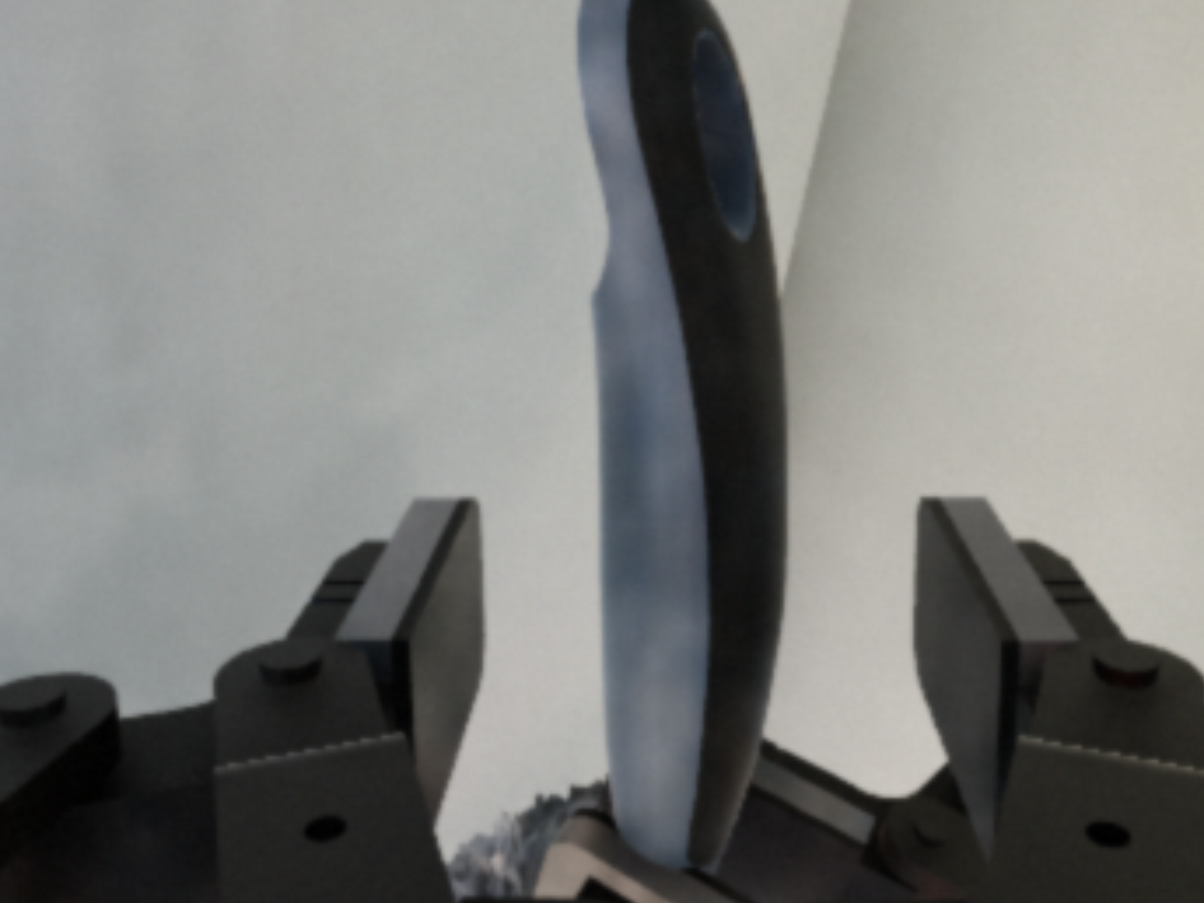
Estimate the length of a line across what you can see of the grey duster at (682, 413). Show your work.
Real size ≈ 2.2 cm
Edge pixels: (599, 417), (787, 409)
Size in the image = √((787 - 599)² + (417 - 409)²) = 188 px
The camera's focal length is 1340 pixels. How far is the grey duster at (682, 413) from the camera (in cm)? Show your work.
Distance from the camera = focal length × real size / size in the image = 1340 × 2.2 / 188 = 15.7 cm
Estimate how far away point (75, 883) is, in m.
0.099
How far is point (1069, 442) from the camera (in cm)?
48.1
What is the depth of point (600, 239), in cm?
34.7
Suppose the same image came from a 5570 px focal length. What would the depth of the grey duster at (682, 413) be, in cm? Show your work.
Distance from the camera = focal length × real size / size in the image = 5570 × 2.2 / 188 = 65.2 cm
